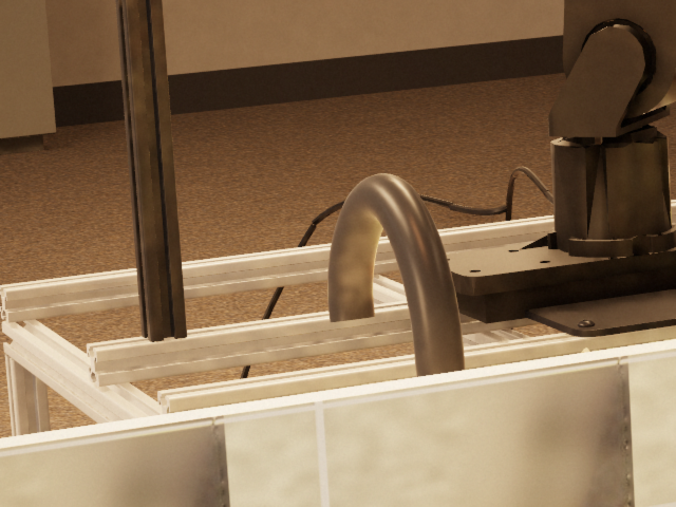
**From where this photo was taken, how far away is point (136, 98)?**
1.34 m

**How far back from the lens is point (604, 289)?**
1.38 m

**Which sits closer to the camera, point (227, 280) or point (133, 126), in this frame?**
Point (133, 126)

